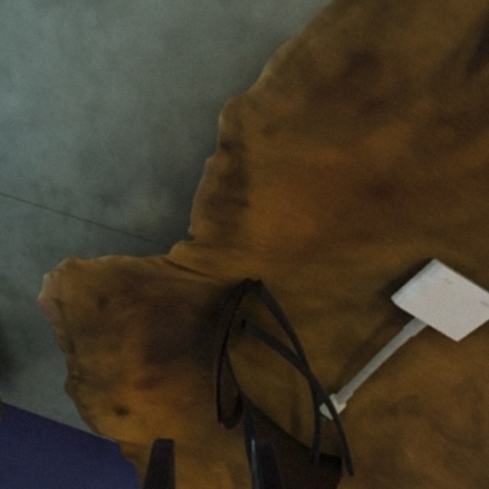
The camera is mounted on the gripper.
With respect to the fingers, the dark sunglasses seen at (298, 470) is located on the right.
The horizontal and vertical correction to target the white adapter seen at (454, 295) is 10.6 cm right and 4.7 cm up.
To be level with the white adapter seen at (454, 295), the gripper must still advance 3.4 cm.
